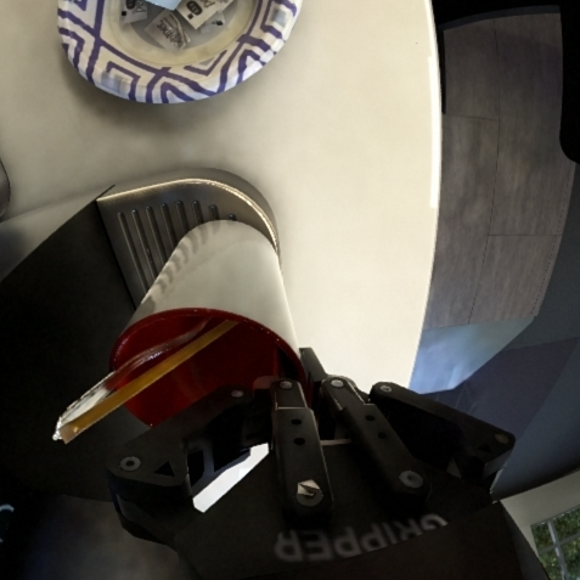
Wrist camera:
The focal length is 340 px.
What's the camera's distance to the light brown stick at (192, 348)?
0.158 meters

how far between the light brown stick at (192, 348) and point (445, 424)
0.118 meters

Please tell me the depth of the metal spoon at (83, 401) as seen from the camera.
0.110 meters

I want to know how far point (151, 153) is from the camera.
0.226 meters

Where along the depth axis is point (469, 200), counting from the camera?
1.151 meters

